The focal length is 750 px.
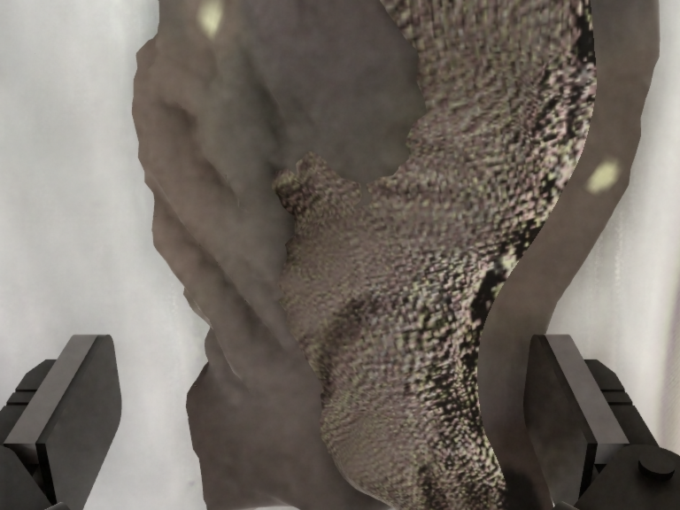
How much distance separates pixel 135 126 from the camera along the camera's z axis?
153 mm

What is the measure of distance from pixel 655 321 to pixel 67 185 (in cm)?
15.8

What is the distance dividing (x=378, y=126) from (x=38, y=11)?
9.1cm

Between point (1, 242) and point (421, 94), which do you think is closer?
point (421, 94)

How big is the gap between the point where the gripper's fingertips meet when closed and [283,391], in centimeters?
1.2

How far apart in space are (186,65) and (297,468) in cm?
9.5

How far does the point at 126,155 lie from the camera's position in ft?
0.628

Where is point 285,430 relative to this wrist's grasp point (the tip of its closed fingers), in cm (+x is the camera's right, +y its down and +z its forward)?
(-0.9, 1.8, 0.8)

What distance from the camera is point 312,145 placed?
0.462 feet

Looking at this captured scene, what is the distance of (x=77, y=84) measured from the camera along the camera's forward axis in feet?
0.594

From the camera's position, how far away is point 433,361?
0.154 meters

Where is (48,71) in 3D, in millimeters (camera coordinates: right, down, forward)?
(-69, -43, 177)

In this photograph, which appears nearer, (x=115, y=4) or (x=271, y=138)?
(x=271, y=138)

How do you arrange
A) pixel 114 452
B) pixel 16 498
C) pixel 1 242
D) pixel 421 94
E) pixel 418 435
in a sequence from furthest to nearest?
pixel 114 452
pixel 1 242
pixel 418 435
pixel 421 94
pixel 16 498

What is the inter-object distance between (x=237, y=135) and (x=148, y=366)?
93 mm

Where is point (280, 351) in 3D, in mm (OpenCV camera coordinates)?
(-13, 21, 162)

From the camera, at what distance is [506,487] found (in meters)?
0.165

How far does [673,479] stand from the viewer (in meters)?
0.109

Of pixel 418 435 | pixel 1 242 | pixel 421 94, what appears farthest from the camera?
pixel 1 242

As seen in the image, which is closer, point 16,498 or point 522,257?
point 16,498

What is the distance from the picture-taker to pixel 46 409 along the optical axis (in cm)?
12.7

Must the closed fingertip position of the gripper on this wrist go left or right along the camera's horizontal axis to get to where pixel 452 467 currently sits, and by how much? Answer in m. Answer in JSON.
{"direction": "right", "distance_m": 0.028}

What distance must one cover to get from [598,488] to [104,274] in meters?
0.138

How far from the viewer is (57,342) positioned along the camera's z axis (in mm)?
198

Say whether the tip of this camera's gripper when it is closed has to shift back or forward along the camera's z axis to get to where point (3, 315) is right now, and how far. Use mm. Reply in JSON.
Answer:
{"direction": "forward", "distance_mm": 25}

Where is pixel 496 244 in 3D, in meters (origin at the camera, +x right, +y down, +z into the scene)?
(0.030, -0.002, 0.145)
